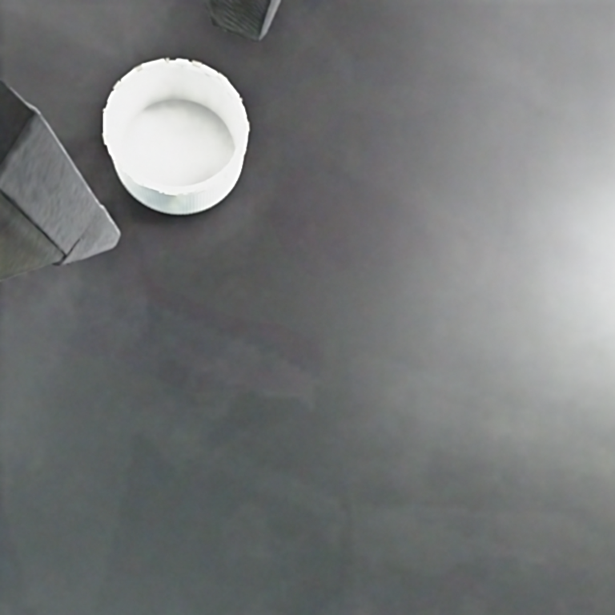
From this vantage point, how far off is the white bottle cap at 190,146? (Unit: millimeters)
164

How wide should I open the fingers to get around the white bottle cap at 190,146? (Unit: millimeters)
30

